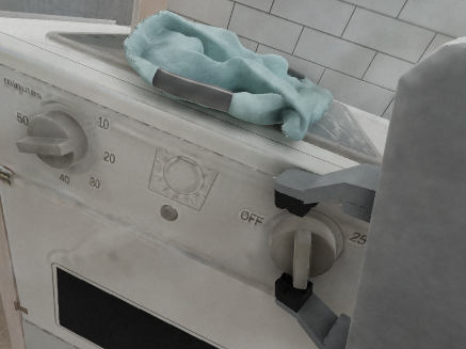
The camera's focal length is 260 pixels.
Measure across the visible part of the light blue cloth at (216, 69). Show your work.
True span ≈ 16.4 cm
Endpoints: (126, 38), (328, 108)
Apparent span = √((328 − 126)² + (108 − 38)²) = 214 px
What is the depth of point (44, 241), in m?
0.235
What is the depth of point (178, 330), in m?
0.233
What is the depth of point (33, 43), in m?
0.182
